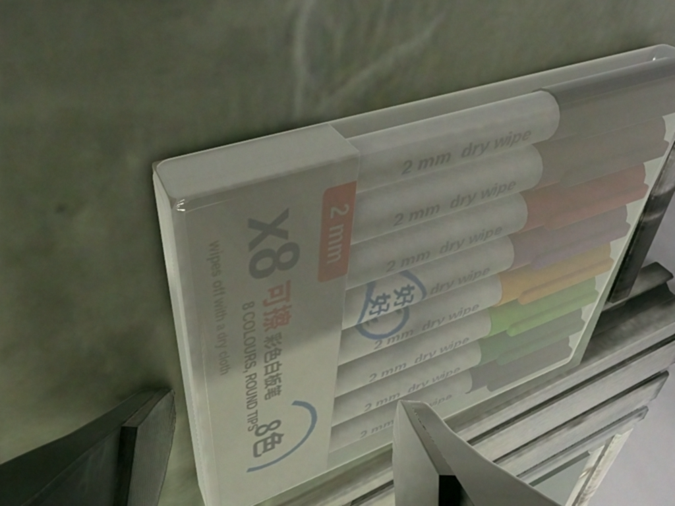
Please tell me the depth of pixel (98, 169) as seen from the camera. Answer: 10.2 cm.
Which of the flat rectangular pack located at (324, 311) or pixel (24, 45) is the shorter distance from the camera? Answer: Pixel (24, 45).
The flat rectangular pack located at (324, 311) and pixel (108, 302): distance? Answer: 3.9 cm.
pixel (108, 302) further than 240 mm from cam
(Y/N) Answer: N.
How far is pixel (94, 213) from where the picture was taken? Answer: 10.7 cm.
